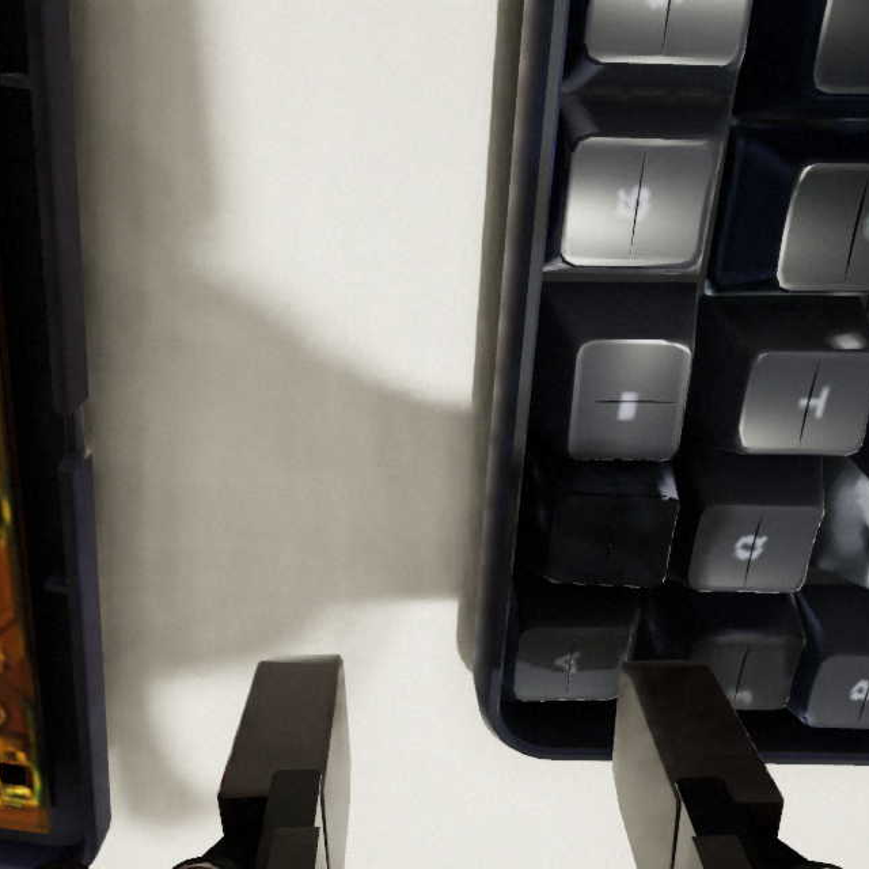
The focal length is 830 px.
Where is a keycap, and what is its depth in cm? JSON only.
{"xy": [827, 197], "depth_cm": 7.8}
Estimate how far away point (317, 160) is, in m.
0.088
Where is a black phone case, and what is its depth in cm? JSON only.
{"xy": [516, 725], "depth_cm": 11.2}
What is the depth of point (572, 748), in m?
0.109
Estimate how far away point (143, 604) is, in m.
0.113
